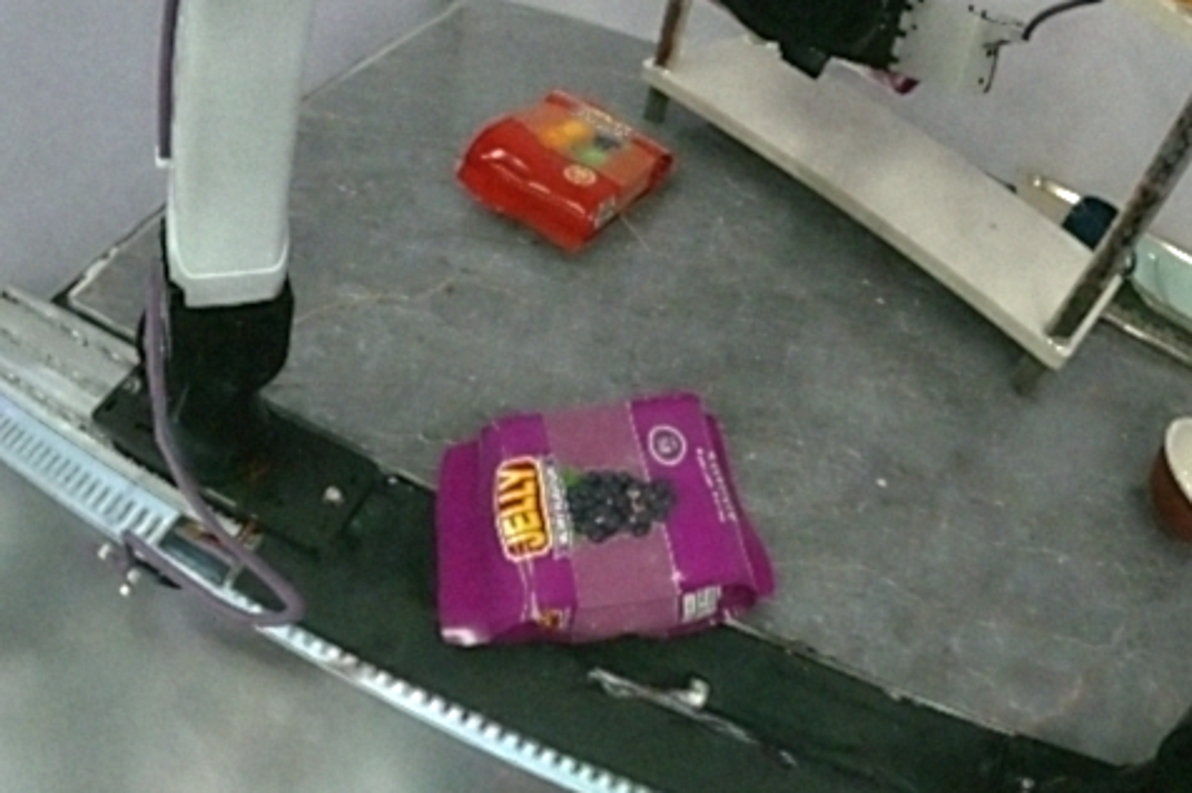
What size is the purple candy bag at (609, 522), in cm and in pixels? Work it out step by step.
True span ≈ 18.5 cm
Edges: (439, 545), (742, 505)
Apparent span = √((742 - 439)² + (545 - 505)²) = 306 px
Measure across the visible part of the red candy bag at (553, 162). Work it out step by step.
True span ≈ 13.8 cm
Edges: (493, 122), (625, 210)
Apparent span = √((625 - 493)² + (210 - 122)²) = 159 px
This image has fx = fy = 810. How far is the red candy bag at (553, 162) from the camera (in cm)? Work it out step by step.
Depth = focal length × true span / apparent span = 810 × 13.8 / 159 = 70.3 cm
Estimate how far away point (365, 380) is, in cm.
55.2
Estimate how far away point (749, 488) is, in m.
0.540
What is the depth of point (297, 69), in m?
0.293
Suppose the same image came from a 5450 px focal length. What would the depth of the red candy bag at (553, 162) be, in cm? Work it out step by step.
Depth = focal length × true span / apparent span = 5450 × 13.8 / 159 = 473.0 cm
